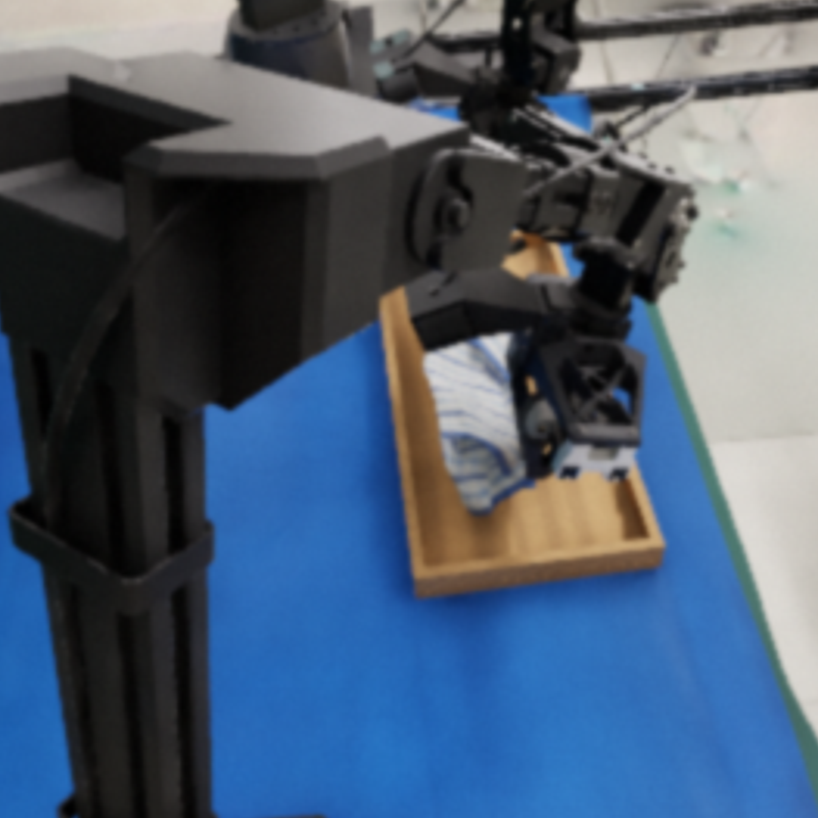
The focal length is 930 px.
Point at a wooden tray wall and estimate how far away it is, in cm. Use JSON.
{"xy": [629, 558], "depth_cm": 63.0}
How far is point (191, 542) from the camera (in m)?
0.22
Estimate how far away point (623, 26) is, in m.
1.16
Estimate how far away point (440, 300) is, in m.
0.50
